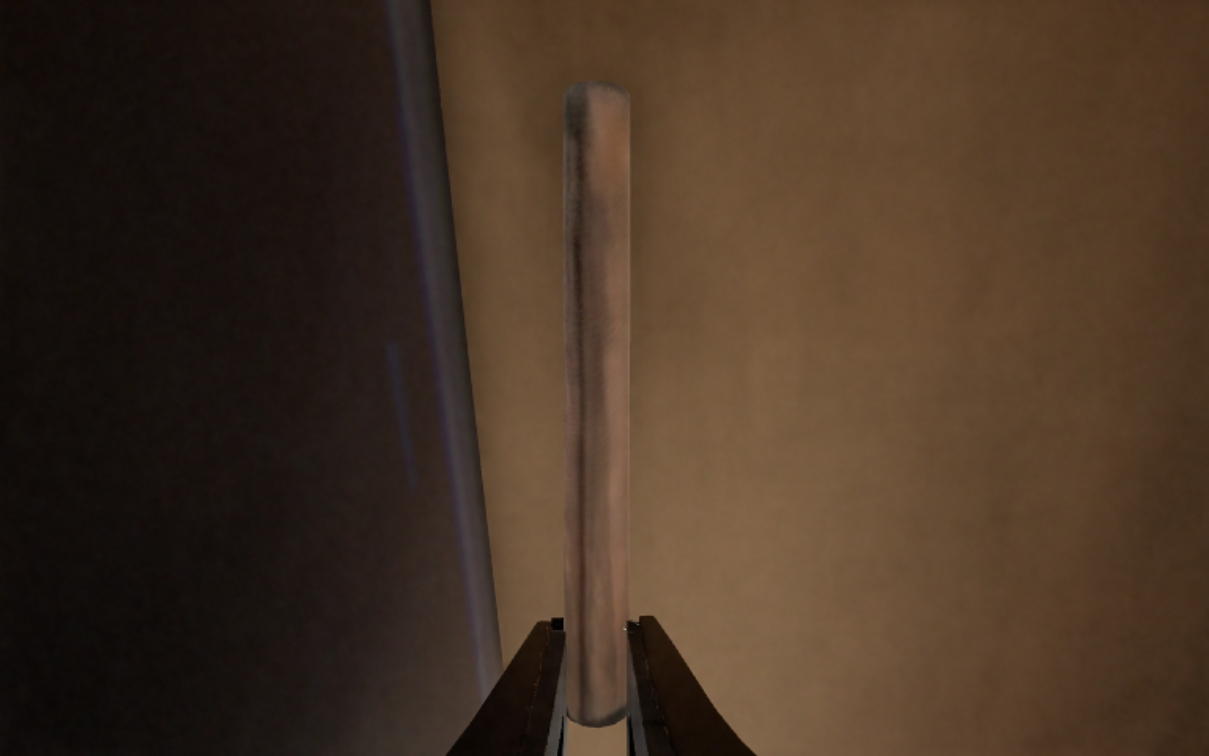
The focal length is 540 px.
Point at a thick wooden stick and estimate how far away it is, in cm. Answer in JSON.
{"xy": [594, 252], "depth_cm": 8.3}
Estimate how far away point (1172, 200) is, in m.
0.110
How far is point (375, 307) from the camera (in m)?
0.082
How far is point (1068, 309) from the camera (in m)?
0.118
